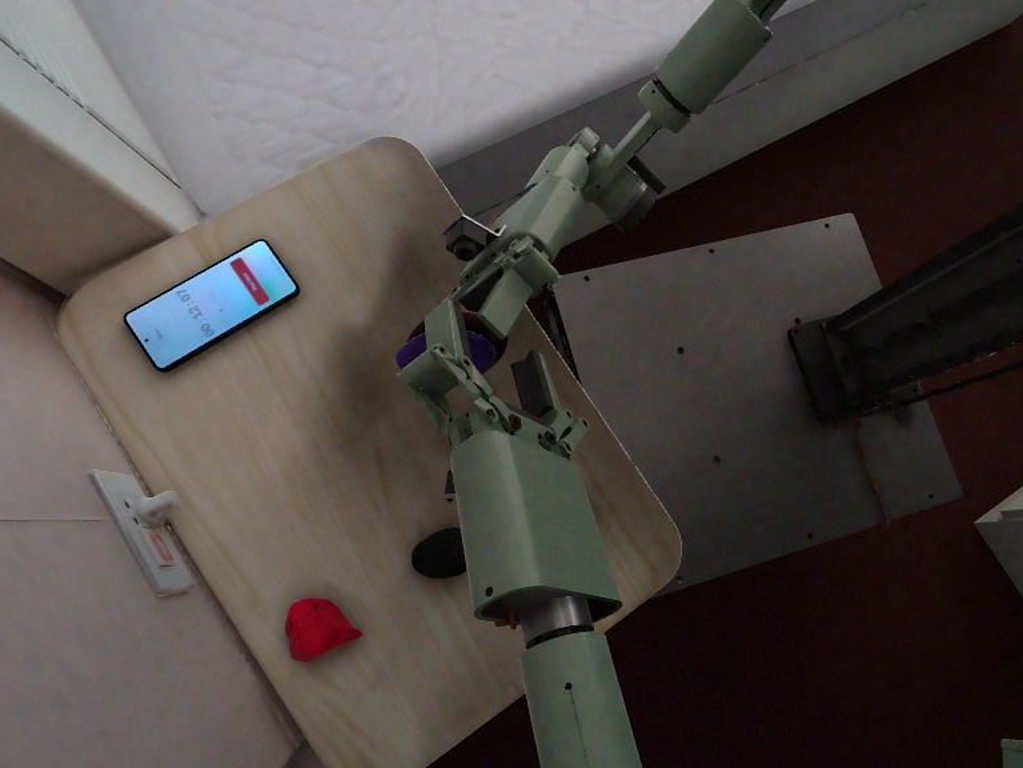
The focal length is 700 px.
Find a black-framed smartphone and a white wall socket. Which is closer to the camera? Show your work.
Black-framed smartphone: pixel (248, 291), depth ≈ 73.7 cm
White wall socket: pixel (163, 555), depth ≈ 61.3 cm
Depths: 61.3 < 73.7
Closer: white wall socket
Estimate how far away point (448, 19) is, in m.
0.989
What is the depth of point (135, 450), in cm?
69.5
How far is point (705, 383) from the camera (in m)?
1.150
